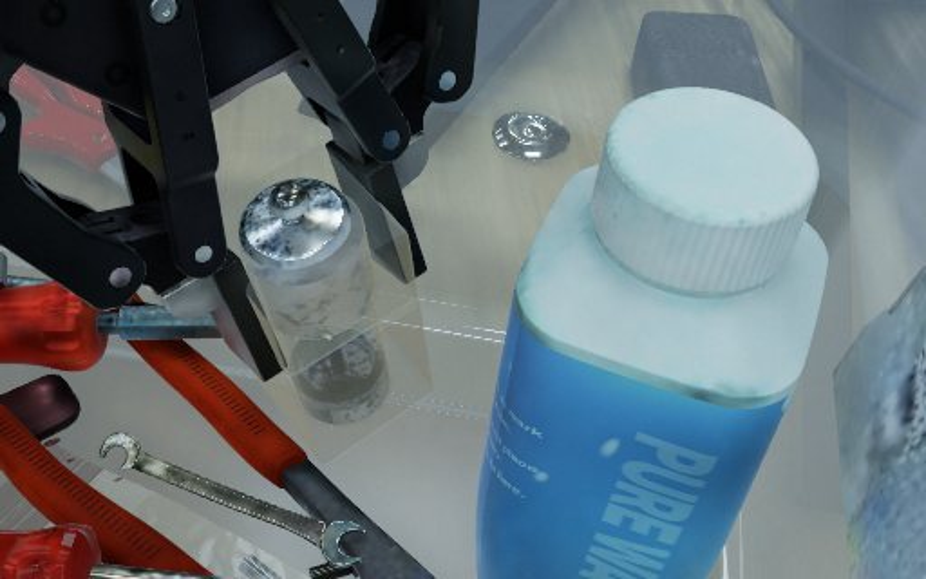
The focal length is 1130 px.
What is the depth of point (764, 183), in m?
0.204
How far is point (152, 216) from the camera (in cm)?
25.1
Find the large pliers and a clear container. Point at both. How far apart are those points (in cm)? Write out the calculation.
Large pliers: pixel (308, 491), depth ≈ 31.2 cm
Clear container: pixel (339, 389), depth ≈ 29.4 cm
Offset across the image ≈ 3.1 cm
Depth offset = 31.2 - 29.4 = 1.8 cm
Straight-line distance = sqrt(offset across the image^2 + depth offset^2) = sqrt(3.1^2 + 1.8^2) = 3.6 cm
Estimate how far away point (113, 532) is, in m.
0.290
